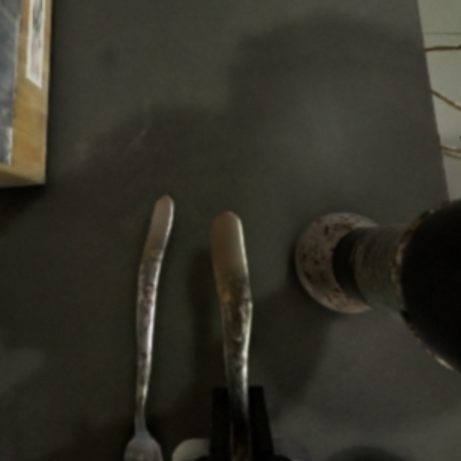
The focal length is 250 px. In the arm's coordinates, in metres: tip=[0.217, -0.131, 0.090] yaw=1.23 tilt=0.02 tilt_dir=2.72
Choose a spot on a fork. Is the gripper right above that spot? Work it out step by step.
Fork: pixel (146, 443)
Spot straight below the gripper: (235, 363)
Error right in the picture: about -0.051 m
Error up in the picture: about -0.039 m
Picture right, in the arm's axes = (cos(yaw), sin(yaw)) = (cos(1.23), sin(1.23)) = (0.334, 0.942)
Picture up, in the arm's axes = (-sin(yaw), cos(yaw)) = (-0.942, 0.334)
Move = error right * picture right + error up * picture up = -0.051 * (0.334, 0.942) + (-0.039) * (-0.942, 0.334) = (0.020, -0.061) m
New position = tip + move = (0.217, -0.131) + (0.020, -0.061) = (0.237, -0.192) m
Length of the move = sqrt(0.020^2 + (-0.061)^2) = 0.064 m
Lined up (within 0.02 m)? 0.064 >= 0.02, so no
